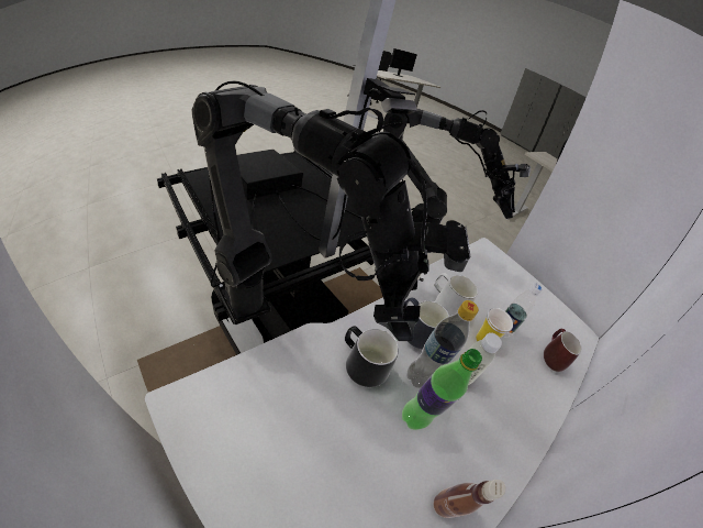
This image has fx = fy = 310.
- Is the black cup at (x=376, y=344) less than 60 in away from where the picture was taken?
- yes
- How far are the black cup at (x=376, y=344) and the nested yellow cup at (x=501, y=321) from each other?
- 13.5 in
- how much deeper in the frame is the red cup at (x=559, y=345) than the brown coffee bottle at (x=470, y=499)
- 12.9 in
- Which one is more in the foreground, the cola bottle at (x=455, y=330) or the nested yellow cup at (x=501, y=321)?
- the cola bottle
